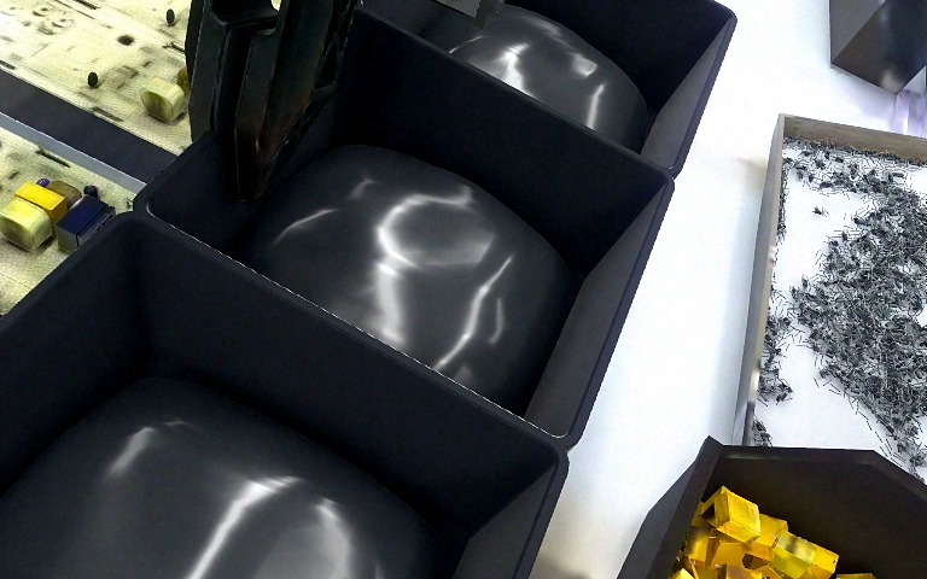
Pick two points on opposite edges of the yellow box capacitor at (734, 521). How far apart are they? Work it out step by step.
Physical span ≈ 1.8 cm
Edge pixels: (728, 535), (746, 499)
Span in the image = √((746 − 728)² + (535 − 499)²) = 40 px
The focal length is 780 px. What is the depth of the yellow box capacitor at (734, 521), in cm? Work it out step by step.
Depth = focal length × physical span / span in the image = 780 × 1.8 / 40 = 35.1 cm
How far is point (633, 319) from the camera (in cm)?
47.7
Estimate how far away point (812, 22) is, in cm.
76.5
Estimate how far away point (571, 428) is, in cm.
18.8
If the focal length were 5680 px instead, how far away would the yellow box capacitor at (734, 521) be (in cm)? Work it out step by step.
Depth = focal length × physical span / span in the image = 5680 × 1.8 / 40 = 255.6 cm
